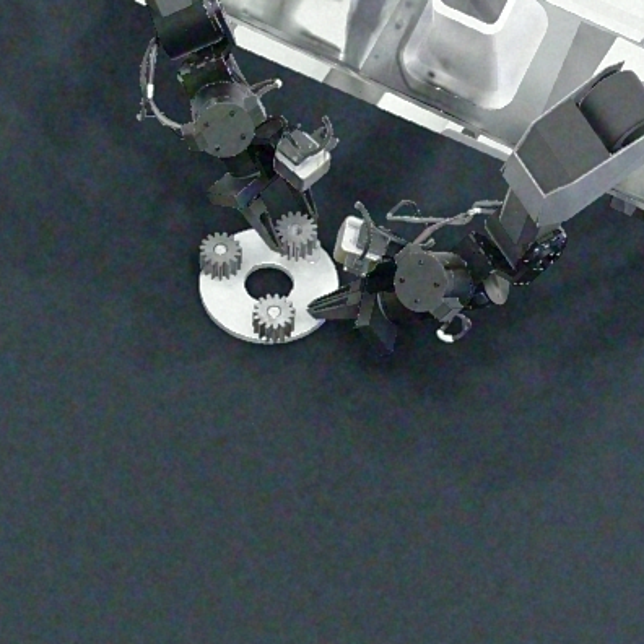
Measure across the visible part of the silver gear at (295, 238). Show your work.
Actual size ~ 4.8 cm
Edge pixels: (295, 213), (295, 261)
Apparent size = 261 - 213 = 48 px
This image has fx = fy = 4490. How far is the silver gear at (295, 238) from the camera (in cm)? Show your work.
Depth = focal length * actual size / apparent size = 4490 * 4.8 / 48 = 449.0 cm
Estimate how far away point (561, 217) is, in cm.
419.4
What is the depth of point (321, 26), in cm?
470.3
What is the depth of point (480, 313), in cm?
445.4
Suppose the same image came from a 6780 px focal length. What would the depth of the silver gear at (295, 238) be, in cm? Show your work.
Depth = focal length * actual size / apparent size = 6780 * 4.8 / 48 = 678.0 cm
